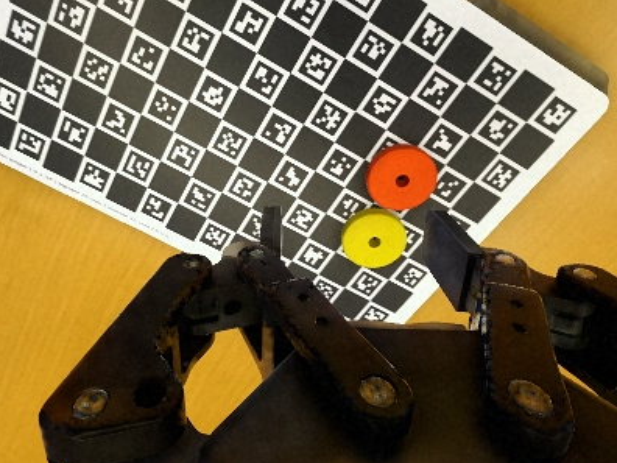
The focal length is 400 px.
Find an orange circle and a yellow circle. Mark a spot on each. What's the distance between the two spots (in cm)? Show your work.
Orange circle: pixel (404, 153), depth ≈ 21.5 cm
Yellow circle: pixel (357, 250), depth ≈ 24.3 cm
Offset across the image ≈ 5.9 cm
Depth offset = 24.3 - 21.5 = 2.8 cm
Distance = √(offset across the image² + depth offset²) = √(5.9² + 2.8²) = 6.5 cm
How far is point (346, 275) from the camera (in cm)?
26.0
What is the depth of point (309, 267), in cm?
25.9
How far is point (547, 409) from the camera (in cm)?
6.6
